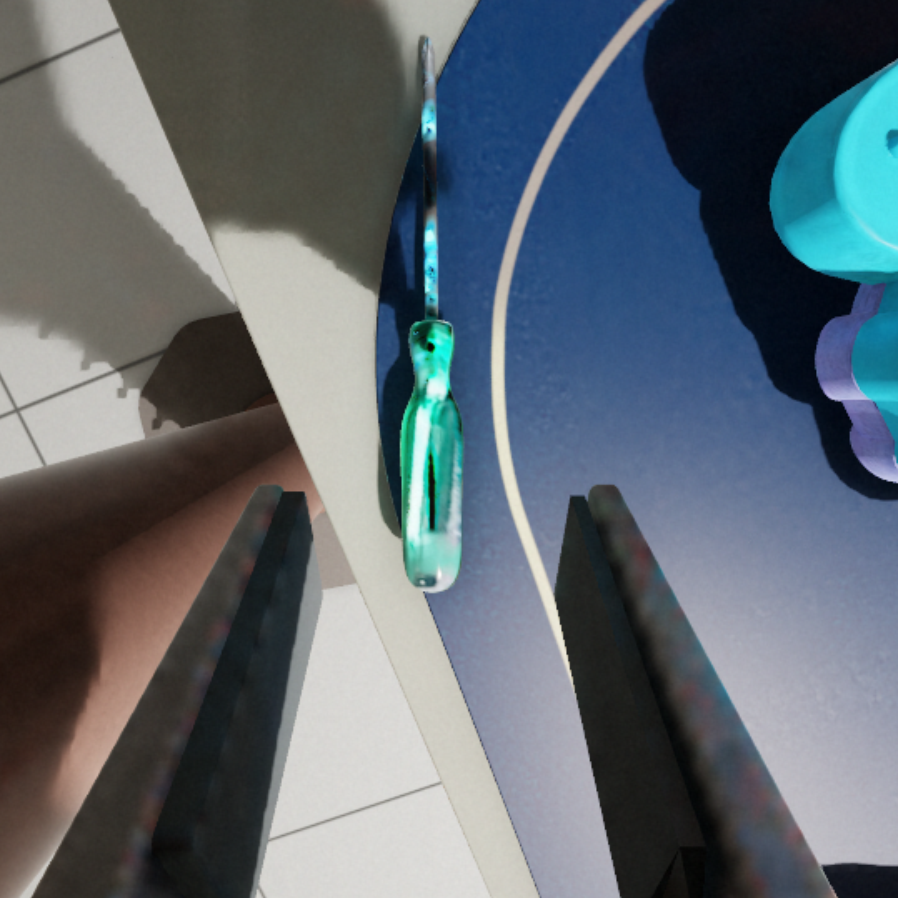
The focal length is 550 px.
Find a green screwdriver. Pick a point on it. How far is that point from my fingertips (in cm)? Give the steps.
Where the fingertips would meet: pixel (436, 546), depth ≈ 8.2 cm
Green screwdriver: pixel (430, 404), depth ≈ 13.0 cm
Ahead = object depth - fingertip depth = 13.0 - 8.2 = 4.8 cm
Right of the fingertips ≈ -0.2 cm
Down from the fingertips ≈ -2.5 cm
Straight-line distance = √(ahead² + right² + down²) = √(4.8² + (-0.2)² + (-2.5)²) = 5.4 cm
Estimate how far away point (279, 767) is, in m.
0.064
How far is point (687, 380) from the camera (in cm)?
14.2
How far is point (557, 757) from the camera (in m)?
0.160
